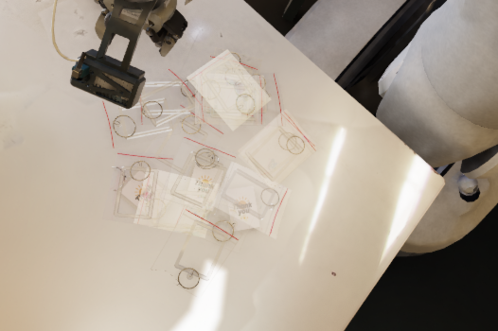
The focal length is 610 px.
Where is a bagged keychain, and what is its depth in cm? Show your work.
Pixel: (200, 163)
Edge pixels: (189, 203), (210, 143)
Span in pixels = √((210 - 189)² + (203 - 143)²) = 64 px
True span ≈ 8.2 cm
Depth = focal length · true span / span in pixels = 610 · 8.2 / 64 = 78.2 cm
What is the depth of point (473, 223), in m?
1.30
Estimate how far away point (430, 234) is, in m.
1.27
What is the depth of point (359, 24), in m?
1.35
